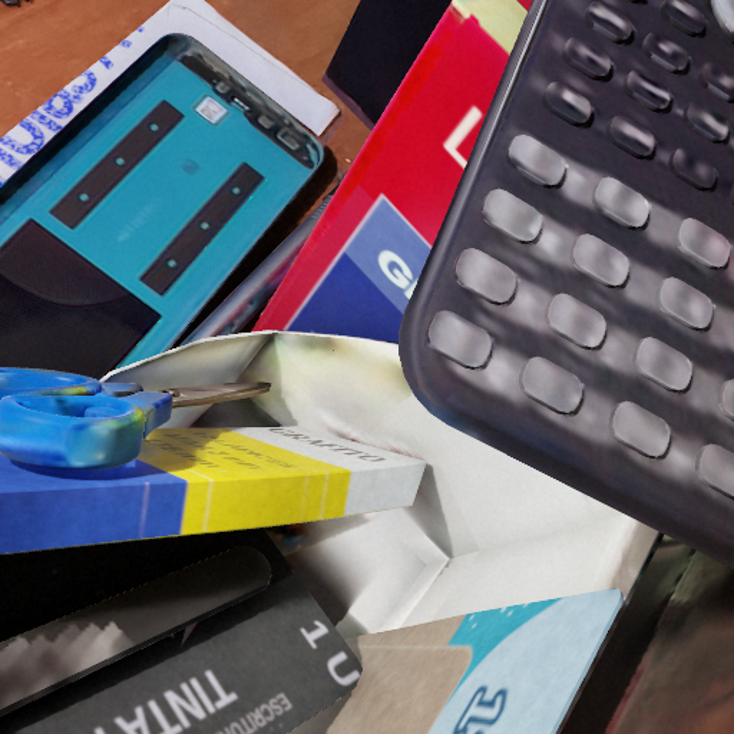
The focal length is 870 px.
### Can you tell if pixel (58,311) is more than 5.5 inches away from the camera?
Options: Yes | No
Yes

### Check whether pixel (45,400) lies at a greater depth than pixel (377,644).
Options: Yes | No
No

### Verify: pixel (12,577) has smaller depth from the camera than pixel (189,265).
Options: Yes | No
Yes

### Please report the distance between the lens and pixel (95,694).
Options: 14.2 inches | 7.4 inches
7.4 inches

### Pixel (599,9) and the blue scissors seen at (36,416): which of them is farther from the lens?
Options: the blue scissors seen at (36,416) | pixel (599,9)
the blue scissors seen at (36,416)

### Tell me the distance between the blue scissors seen at (36,416) and pixel (12,577).
Options: 5.3 inches | 1.9 inches | 3.2 inches | 1.1 inches
1.9 inches

